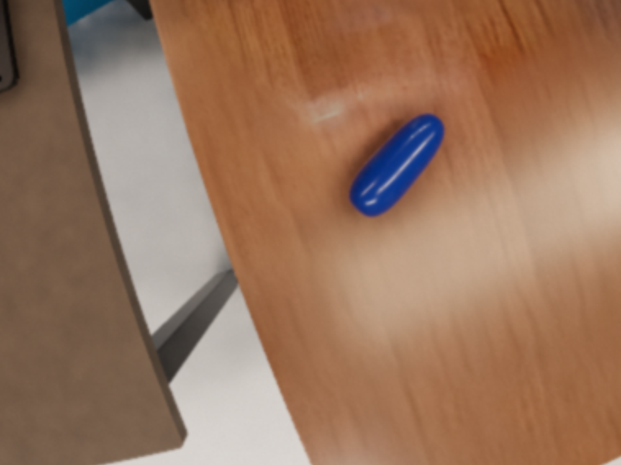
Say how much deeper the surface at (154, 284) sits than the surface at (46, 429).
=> 75.8 cm
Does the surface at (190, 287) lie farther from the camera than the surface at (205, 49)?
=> yes
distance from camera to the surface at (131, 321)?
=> 50.2 cm
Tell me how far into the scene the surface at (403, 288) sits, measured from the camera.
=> 51.7 cm
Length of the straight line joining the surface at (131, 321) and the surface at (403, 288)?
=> 23.9 cm
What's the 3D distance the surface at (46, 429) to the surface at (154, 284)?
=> 76.7 cm
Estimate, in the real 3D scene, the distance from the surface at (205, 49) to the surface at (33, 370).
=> 33.1 cm
